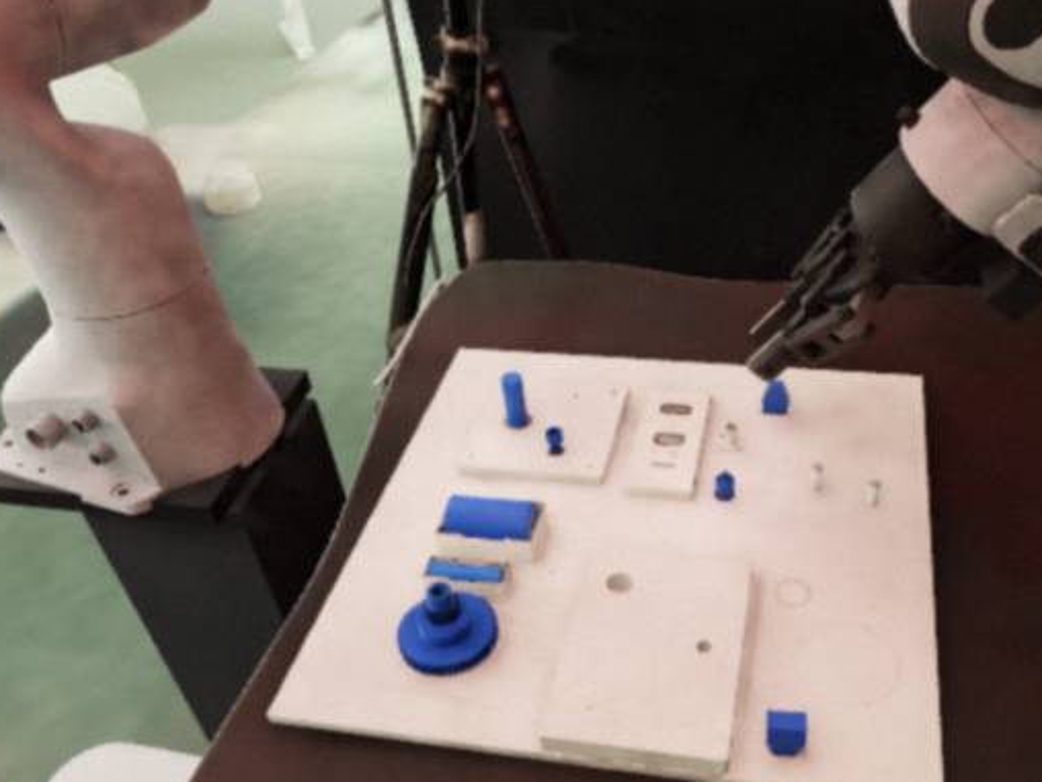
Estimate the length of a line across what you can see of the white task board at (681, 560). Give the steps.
True size ≈ 38.4 cm
Opposite edges: (369, 517), (932, 596)
Apparent size = √((932 - 369)² + (596 - 517)²) = 569 px
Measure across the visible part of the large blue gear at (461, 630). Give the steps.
True size ≈ 6.1 cm
Opposite edges: (400, 650), (496, 620)
Apparent size = √((496 - 400)² + (650 - 620)²) = 101 px
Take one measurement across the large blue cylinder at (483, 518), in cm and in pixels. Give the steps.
True size ≈ 6.0 cm
Opposite edges: (445, 515), (534, 522)
Apparent size = √((534 - 445)² + (522 - 515)²) = 89 px
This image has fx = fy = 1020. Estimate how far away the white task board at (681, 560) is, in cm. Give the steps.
Distance from the camera = focal length × true size / apparent size = 1020 × 38.4 / 569 = 68.8 cm
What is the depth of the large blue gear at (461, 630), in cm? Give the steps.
Distance from the camera = focal length × true size / apparent size = 1020 × 6.1 / 101 = 61.6 cm
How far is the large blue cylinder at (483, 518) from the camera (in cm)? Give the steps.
Distance from the camera = focal length × true size / apparent size = 1020 × 6.0 / 89 = 68.8 cm
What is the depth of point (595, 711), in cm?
57.3
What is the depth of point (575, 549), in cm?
68.9
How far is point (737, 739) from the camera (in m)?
0.57
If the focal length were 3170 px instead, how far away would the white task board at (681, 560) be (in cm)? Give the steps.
Distance from the camera = focal length × true size / apparent size = 3170 × 38.4 / 569 = 213.9 cm
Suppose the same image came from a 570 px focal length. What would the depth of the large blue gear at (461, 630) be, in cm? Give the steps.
Distance from the camera = focal length × true size / apparent size = 570 × 6.1 / 101 = 34.4 cm
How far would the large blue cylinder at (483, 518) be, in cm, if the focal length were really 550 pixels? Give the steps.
Distance from the camera = focal length × true size / apparent size = 550 × 6.0 / 89 = 37.1 cm
